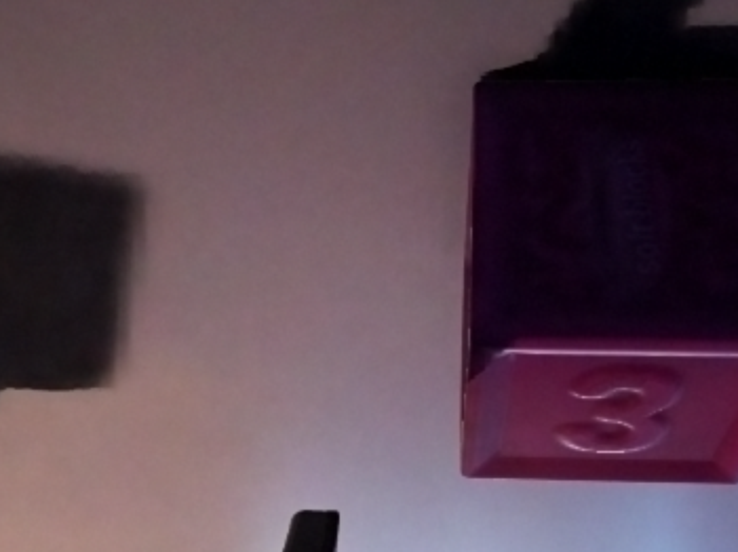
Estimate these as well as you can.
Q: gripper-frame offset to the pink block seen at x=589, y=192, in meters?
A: left 0.003 meters, up 0.054 meters, forward 0.017 meters
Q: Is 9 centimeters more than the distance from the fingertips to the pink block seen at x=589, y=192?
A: yes
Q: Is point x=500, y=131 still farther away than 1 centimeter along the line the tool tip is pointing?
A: yes
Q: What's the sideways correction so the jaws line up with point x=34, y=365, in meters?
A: left 0.136 meters
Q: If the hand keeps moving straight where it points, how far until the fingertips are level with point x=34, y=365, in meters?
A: about 0.115 meters
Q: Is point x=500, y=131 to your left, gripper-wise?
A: yes
